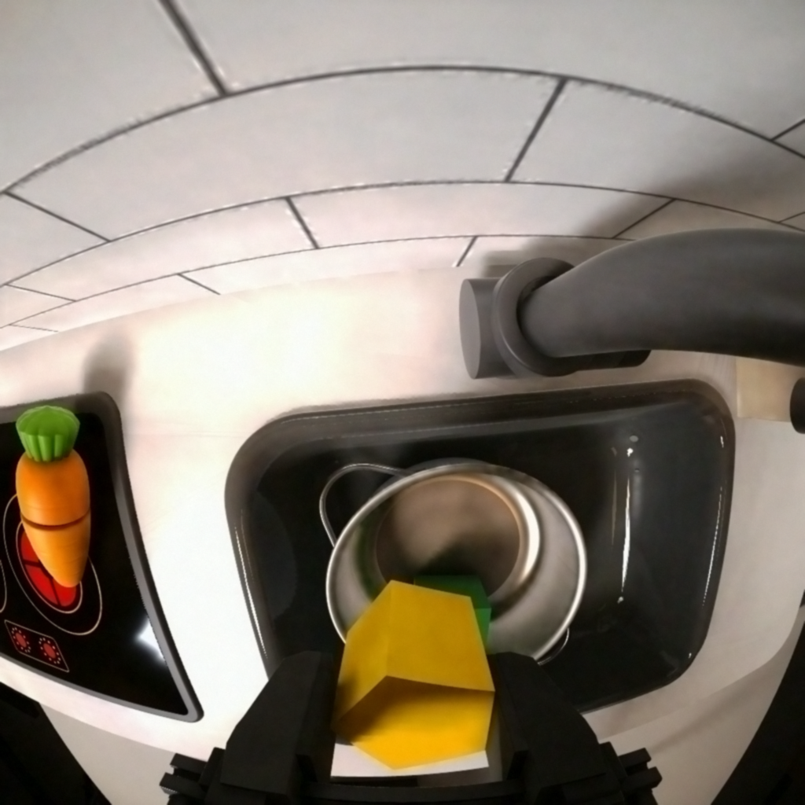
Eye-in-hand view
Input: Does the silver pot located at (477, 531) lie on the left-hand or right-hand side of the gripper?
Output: right
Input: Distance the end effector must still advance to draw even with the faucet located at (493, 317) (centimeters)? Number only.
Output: 3.0
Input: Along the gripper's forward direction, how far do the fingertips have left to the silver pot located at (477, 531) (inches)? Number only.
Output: 5.0
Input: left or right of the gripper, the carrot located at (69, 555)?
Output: left
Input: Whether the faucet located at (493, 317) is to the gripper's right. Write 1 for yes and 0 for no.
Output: 1
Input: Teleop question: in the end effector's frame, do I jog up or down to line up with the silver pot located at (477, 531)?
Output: down
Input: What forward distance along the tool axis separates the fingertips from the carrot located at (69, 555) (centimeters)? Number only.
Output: 4.0
